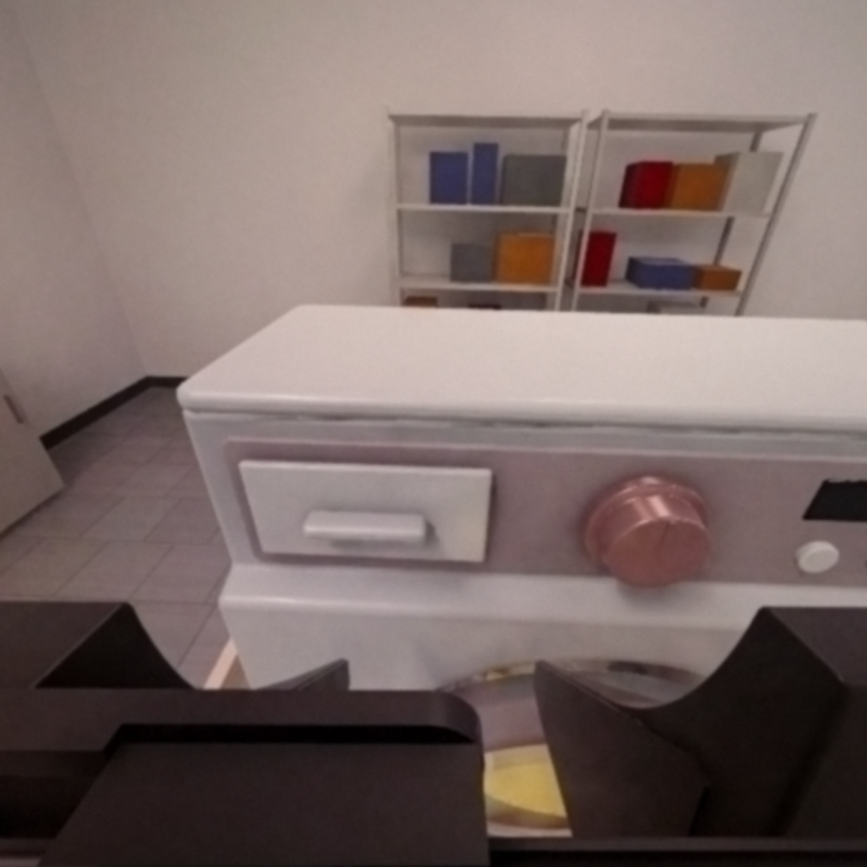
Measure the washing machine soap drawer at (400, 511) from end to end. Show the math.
Real size ≈ 9.9 cm
Edges: (250, 505), (488, 515)
Size in the image = √((488 − 250)² + (515 − 505)²) = 238 px
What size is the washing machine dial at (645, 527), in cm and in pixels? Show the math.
Real size ≈ 4.7 cm
Edges: (640, 476), (652, 588)
Size in the image = √((652 − 640)² + (588 − 476)²) = 113 px
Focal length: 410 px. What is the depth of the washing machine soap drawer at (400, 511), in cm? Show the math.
Distance = focal length × real size / size in the image = 410 × 9.9 / 238 = 17.1 cm
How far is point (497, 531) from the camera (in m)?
0.179
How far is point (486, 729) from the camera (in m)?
0.198
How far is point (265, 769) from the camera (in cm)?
3.1
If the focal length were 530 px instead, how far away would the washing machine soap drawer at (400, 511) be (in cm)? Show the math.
Distance = focal length × real size / size in the image = 530 × 9.9 / 238 = 22.0 cm
